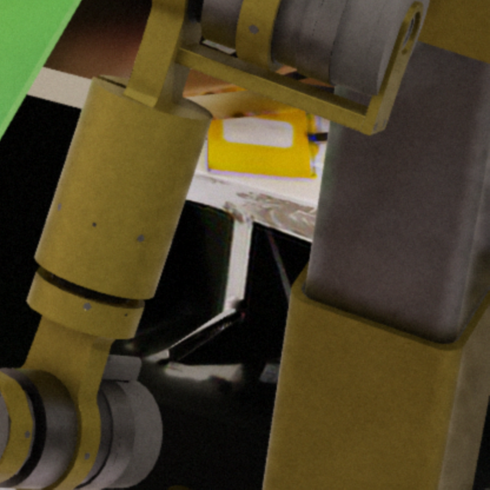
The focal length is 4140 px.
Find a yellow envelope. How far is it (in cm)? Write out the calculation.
Position in the image: (238, 140)
Edge pixels: (207, 144), (308, 144)
Span in pixels = 308 - 207 = 101 px
Actual span: about 9.6 cm
Depth = focal length * actual span / span in pixels = 4140 * 9.6 / 101 = 393.5 cm
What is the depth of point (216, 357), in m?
3.844
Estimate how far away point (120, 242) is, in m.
2.653
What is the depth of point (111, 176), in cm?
264.7
